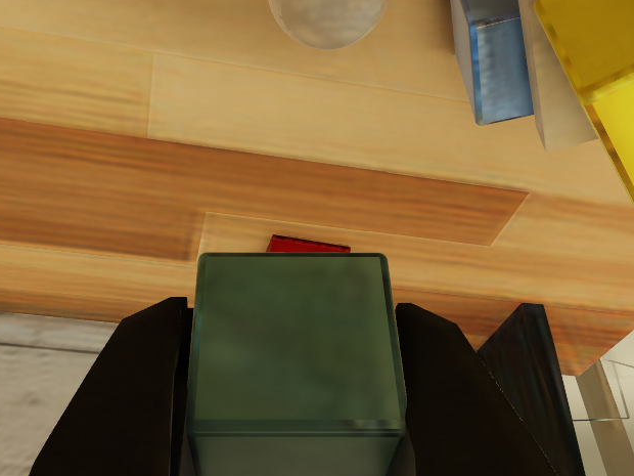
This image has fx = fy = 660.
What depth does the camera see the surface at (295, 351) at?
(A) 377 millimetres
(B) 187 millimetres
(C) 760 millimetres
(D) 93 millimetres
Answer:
(D)
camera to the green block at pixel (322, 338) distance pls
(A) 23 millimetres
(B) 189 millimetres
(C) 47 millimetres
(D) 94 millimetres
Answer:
(D)
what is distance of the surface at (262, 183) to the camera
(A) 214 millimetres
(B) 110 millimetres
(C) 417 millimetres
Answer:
(A)
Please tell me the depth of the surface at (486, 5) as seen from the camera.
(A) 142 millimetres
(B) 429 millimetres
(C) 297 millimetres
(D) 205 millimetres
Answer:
(A)
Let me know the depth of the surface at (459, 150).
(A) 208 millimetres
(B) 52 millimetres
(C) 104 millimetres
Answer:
(A)
